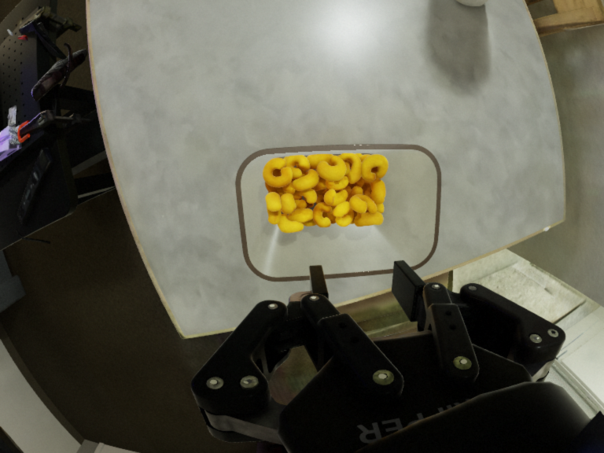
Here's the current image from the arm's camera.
### Where's the surface at 514,184 relative to the claw, left or right?
Right.

### Is the gripper to the left of the surface at 311,215 in the image?
No.

### How far forward is the puff at 331,200, measured from the fingertips along where the gripper points?
Roughly 14.9 cm.

### how far is the surface at 241,9 away from the gripper tips
Roughly 35.8 cm.

### Looking at the image, how far left or right of the fingertips is the puff at 331,200?
Left: 0.1 cm.

